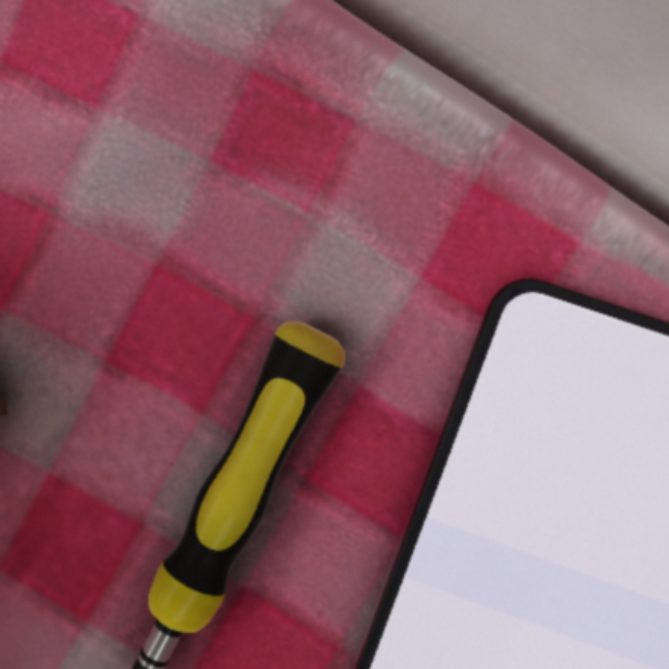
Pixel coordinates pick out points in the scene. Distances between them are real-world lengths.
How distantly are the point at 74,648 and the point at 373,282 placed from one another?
0.412 feet

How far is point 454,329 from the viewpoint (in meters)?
0.218

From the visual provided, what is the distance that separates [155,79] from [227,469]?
9.8 cm

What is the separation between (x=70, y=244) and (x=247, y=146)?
5.2cm

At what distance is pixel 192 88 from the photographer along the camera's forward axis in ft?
0.714

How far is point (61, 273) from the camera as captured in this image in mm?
224

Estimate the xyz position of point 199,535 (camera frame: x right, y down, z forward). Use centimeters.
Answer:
(-3.3, 4.9, 20.9)

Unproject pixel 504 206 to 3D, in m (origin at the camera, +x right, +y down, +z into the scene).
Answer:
(0.040, -0.030, 0.214)

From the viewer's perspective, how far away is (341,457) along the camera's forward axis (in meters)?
0.223

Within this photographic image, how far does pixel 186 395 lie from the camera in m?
0.224

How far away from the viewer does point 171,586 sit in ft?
0.685

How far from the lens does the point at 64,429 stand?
0.743ft

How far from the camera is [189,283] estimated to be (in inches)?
8.74

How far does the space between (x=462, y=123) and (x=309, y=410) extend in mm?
77

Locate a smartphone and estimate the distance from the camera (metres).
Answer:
(574, 556), 0.214 metres
